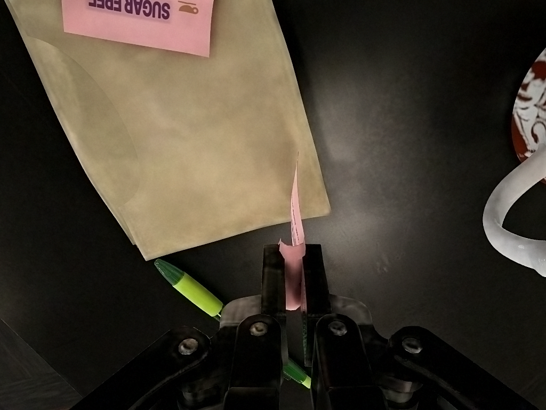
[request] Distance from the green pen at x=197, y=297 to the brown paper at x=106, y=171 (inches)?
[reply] Best guess: 3.5 inches.
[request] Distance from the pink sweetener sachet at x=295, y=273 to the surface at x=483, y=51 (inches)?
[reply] Best guess: 5.4 inches.
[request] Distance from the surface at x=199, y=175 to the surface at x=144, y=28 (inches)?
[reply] Best guess: 2.8 inches.
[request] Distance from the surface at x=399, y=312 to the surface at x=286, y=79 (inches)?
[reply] Best guess: 6.4 inches.
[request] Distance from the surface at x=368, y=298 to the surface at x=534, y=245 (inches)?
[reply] Best guess: 5.0 inches.
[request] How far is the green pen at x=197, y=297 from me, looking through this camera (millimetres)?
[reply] Roughly 250 millimetres.
